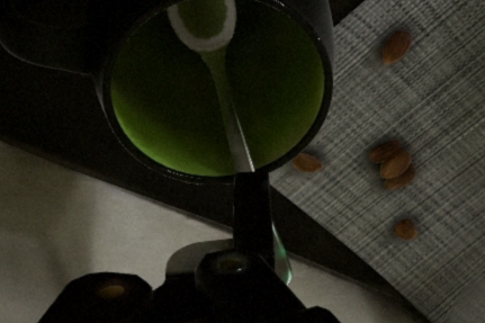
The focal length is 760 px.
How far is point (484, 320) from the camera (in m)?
0.57
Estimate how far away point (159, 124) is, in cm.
34.2
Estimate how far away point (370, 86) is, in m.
0.43
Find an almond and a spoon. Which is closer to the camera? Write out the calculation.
Almond: pixel (411, 169), depth ≈ 46.1 cm
Spoon: pixel (210, 26), depth ≈ 34.8 cm
Compare the depths: 34.8 < 46.1
Closer to the camera: spoon
